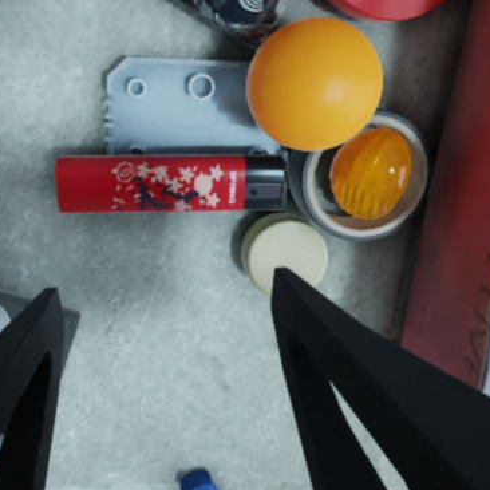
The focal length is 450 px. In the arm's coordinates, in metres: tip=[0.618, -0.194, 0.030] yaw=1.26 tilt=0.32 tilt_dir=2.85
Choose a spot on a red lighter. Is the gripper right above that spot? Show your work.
Red lighter: pixel (212, 192)
Where the gripper would land: (163, 221)
Offset right in the picture ≈ 0.018 m
Offset up in the picture ≈ 0.015 m
Picture right, in the arm's axes = (cos(yaw), sin(yaw)) = (cos(1.26), sin(1.26)) = (0.306, 0.952)
Picture up, in the arm's axes = (-sin(yaw), cos(yaw)) = (-0.952, 0.306)
Move = offset right × picture right + offset up × picture up = 0.018 × (0.306, 0.952) + 0.015 × (-0.952, 0.306) = (-0.009, 0.022) m
New position = tip + move = (0.618, -0.194) + (-0.009, 0.022) = (0.609, -0.172) m
Length of the move = √((-0.009)² + 0.022²) = 0.024 m
Lined up (within 0.02 m)? 0.024 ≥ 0.02, so no
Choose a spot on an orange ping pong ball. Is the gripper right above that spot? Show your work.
Orange ping pong ball: pixel (292, 71)
Where the gripper would land: (163, 221)
Offset right in the picture ≈ 0.038 m
Offset up in the picture ≈ 0.055 m
Picture right, in the arm's axes = (cos(yaw), sin(yaw)) = (cos(1.26), sin(1.26)) = (0.306, 0.952)
Picture up, in the arm's axes = (-sin(yaw), cos(yaw)) = (-0.952, 0.306)
Move = offset right × picture right + offset up × picture up = 0.038 × (0.306, 0.952) + 0.055 × (-0.952, 0.306) = (-0.041, 0.053) m
New position = tip + move = (0.618, -0.194) + (-0.041, 0.053) = (0.577, -0.141) m
Length of the move = √((-0.041)² + 0.053²) = 0.067 m
Lined up (within 0.02 m)? 0.067 ≥ 0.02, so no
